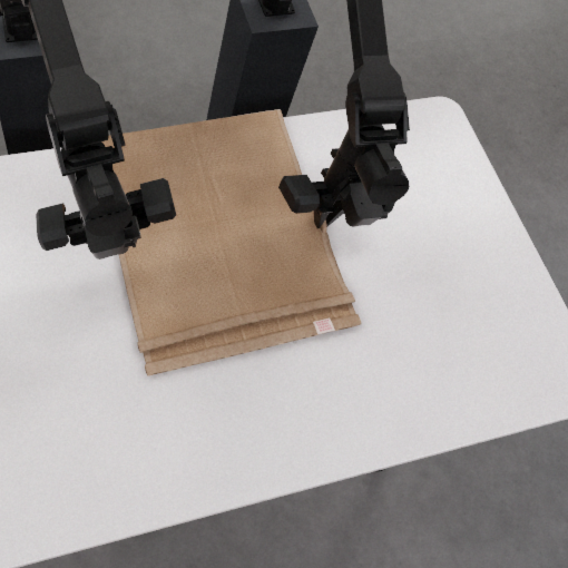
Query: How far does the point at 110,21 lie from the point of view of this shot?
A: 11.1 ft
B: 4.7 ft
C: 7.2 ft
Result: C
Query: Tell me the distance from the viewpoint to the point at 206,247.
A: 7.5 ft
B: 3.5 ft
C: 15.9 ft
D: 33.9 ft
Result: B
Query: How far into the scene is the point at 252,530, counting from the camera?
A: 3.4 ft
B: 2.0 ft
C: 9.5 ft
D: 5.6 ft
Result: D
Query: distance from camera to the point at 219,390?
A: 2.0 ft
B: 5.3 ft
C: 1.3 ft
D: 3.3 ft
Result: D
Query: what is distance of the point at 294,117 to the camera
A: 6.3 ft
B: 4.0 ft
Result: B
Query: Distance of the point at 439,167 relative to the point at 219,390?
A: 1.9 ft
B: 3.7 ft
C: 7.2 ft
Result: A
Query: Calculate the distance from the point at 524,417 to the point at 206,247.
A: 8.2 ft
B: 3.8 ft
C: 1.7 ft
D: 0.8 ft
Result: C
